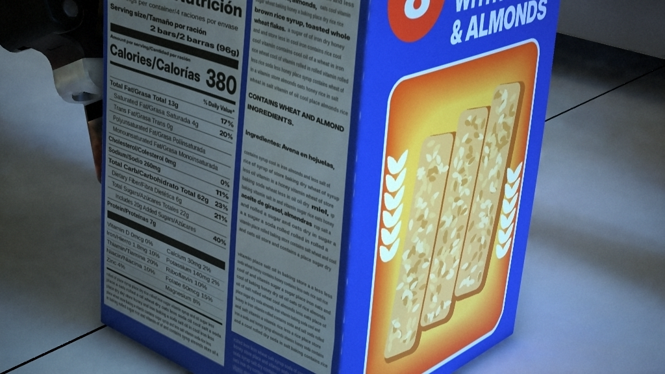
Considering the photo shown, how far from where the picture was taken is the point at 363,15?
28.5 centimetres

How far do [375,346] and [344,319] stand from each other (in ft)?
0.063

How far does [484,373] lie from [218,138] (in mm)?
110

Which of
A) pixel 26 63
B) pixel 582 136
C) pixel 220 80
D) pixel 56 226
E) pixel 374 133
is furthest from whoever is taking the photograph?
pixel 26 63

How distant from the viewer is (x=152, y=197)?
1.151 feet

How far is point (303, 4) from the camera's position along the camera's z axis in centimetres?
29.7

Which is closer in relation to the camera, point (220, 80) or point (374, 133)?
point (374, 133)

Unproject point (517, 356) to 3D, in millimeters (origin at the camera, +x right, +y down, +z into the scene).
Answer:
(56, 52, 383)

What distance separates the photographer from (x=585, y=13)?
0.626m

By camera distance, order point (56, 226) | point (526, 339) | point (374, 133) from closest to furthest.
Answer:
point (374, 133)
point (526, 339)
point (56, 226)

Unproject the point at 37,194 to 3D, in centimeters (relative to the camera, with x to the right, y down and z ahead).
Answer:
(-11.0, 0.3, 46.8)

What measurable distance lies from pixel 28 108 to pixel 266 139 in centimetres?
26.4

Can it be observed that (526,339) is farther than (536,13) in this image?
Yes

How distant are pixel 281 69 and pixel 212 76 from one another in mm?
25

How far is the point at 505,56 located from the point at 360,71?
0.062 metres

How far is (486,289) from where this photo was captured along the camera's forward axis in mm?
369

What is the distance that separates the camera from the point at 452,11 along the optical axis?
0.309 meters

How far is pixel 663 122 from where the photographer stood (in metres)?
0.597

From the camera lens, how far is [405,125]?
0.309 meters

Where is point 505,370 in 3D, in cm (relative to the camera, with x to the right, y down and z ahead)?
(5.2, 5.5, 37.5)

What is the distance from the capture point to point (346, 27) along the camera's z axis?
11.39 inches

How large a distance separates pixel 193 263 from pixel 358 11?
0.318 feet

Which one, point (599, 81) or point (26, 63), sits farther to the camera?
point (599, 81)
